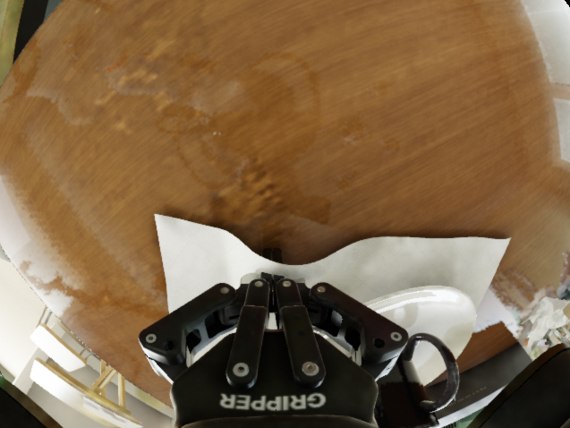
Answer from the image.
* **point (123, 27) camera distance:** 11 centimetres
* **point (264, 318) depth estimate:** 11 centimetres
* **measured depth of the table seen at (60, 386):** 53 centimetres
